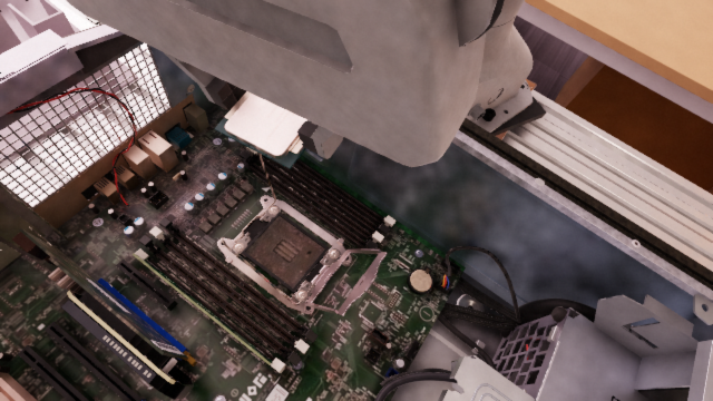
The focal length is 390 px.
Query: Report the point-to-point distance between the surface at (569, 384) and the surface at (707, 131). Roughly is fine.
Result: 136 centimetres.
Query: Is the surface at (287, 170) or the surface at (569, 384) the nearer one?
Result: The surface at (569, 384).
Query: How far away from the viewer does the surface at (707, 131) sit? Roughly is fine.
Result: 119 centimetres.
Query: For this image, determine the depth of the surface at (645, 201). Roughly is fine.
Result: 47 centimetres.
